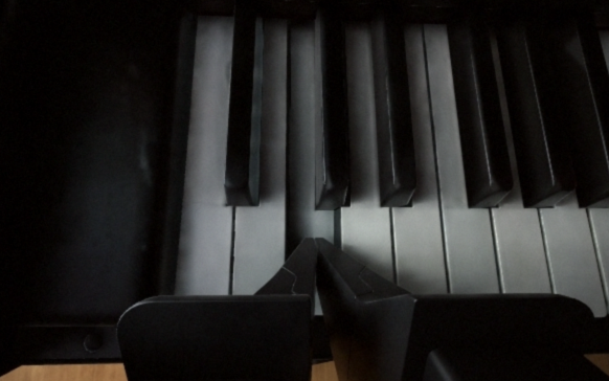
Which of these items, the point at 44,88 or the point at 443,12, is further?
the point at 443,12

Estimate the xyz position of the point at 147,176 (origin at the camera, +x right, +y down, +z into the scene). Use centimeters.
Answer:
(-6.3, -0.6, 9.4)

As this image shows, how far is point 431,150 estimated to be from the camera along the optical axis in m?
0.118

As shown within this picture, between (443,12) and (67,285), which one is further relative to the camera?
(443,12)

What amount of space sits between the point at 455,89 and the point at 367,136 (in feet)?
0.174

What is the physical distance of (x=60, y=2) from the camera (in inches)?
4.09

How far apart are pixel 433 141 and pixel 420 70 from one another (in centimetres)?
3.8

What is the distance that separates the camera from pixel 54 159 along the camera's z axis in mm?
92

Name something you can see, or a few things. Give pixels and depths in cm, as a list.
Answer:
- white piano key (299, 189): 11.7 cm

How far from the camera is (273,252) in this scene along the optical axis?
10.4 centimetres

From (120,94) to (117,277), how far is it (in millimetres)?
74

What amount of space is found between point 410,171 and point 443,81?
0.194 ft

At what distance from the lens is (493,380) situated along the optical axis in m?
0.034

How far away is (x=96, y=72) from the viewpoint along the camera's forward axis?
0.328ft

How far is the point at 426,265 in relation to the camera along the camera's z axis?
0.354 ft

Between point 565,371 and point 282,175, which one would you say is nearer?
point 565,371

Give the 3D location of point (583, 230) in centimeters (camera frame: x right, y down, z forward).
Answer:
(12.9, 1.9, 11.7)

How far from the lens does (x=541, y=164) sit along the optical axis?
0.366 ft
